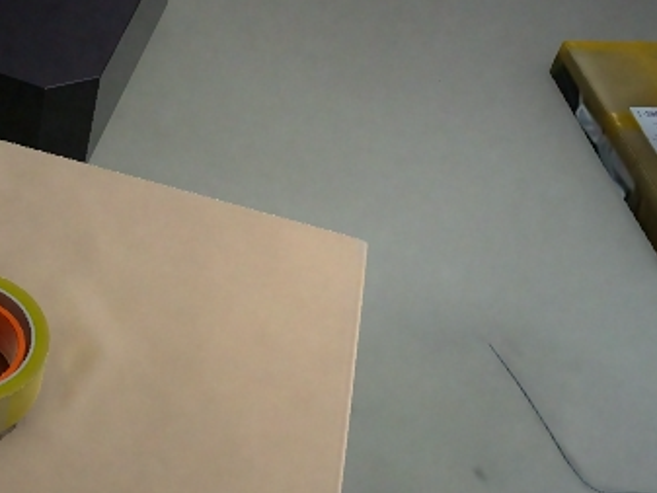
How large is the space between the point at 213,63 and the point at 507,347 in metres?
0.763

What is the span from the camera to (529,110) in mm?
2314

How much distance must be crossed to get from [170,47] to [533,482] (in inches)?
40.38

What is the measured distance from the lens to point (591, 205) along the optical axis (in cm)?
217.6

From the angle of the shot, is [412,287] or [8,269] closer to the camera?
[8,269]

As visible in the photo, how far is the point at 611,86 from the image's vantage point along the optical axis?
7.516 feet

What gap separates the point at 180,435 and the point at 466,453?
3.444ft

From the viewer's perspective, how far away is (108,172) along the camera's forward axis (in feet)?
2.847

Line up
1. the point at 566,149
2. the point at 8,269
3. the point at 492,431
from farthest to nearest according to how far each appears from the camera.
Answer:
the point at 566,149 → the point at 492,431 → the point at 8,269

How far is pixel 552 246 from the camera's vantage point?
2072 mm

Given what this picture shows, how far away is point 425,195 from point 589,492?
60.7 centimetres

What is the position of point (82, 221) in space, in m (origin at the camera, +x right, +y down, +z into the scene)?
(-0.177, -0.018, 0.830)

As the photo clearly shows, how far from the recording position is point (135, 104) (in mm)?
2009

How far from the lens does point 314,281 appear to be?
0.855 metres

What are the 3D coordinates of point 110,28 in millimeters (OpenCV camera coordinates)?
(-334, -335, 1754)

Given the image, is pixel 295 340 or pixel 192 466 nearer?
pixel 192 466

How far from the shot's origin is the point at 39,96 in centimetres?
164.4
